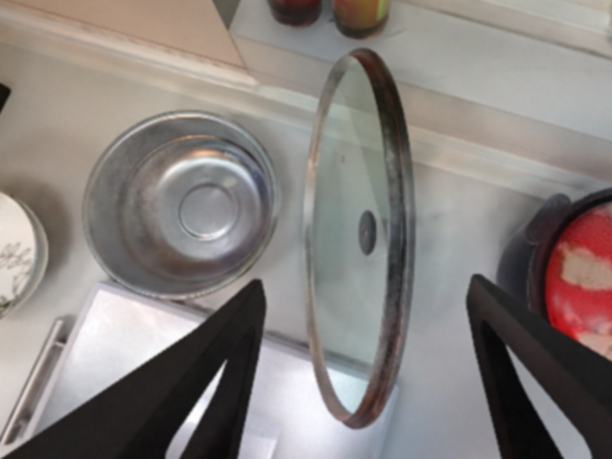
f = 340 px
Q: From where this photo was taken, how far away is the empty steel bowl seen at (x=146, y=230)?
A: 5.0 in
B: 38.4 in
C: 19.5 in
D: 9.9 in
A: C
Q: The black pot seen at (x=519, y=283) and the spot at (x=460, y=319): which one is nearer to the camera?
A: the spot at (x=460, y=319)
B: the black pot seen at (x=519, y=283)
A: B
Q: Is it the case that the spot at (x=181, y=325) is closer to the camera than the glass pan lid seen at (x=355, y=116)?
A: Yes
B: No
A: B
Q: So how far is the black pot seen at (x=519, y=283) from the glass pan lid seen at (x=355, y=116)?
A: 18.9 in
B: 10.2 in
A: B
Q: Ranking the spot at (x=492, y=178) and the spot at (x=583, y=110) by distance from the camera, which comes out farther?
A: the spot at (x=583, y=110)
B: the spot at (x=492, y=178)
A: B
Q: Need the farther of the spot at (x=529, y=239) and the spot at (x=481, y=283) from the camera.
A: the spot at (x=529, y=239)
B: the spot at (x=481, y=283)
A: A
